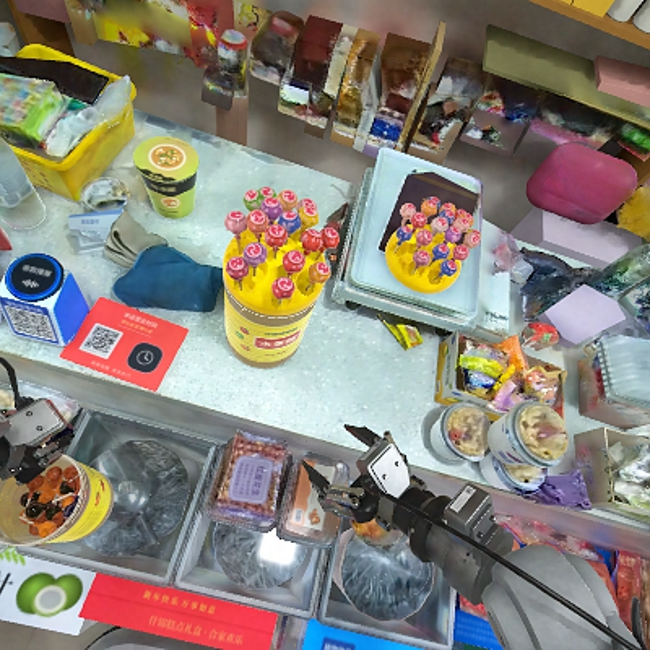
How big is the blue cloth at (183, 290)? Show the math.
True span ≈ 16.0 cm
Opposite edges: (130, 268), (216, 304)
Span in the image = √((216 − 130)² + (304 − 268)²) = 93 px
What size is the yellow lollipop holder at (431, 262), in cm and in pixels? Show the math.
True span ≈ 15.2 cm
Opposite edges: (409, 287), (451, 203)
Span in the image = √((451 − 409)² + (287 − 203)²) = 94 px
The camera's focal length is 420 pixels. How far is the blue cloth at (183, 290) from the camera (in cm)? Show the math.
Depth = focal length × true span ÷ span in the image = 420 × 16.0 ÷ 93 = 72.3 cm
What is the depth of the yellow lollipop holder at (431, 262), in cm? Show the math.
Depth = focal length × true span ÷ span in the image = 420 × 15.2 ÷ 94 = 67.9 cm
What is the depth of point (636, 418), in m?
0.78
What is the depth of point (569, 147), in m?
1.40
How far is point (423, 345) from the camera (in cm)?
81.9
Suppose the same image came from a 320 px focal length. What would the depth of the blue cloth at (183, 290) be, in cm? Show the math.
Depth = focal length × true span ÷ span in the image = 320 × 16.0 ÷ 93 = 55.1 cm
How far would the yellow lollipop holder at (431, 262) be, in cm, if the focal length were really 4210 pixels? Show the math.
Depth = focal length × true span ÷ span in the image = 4210 × 15.2 ÷ 94 = 680.8 cm
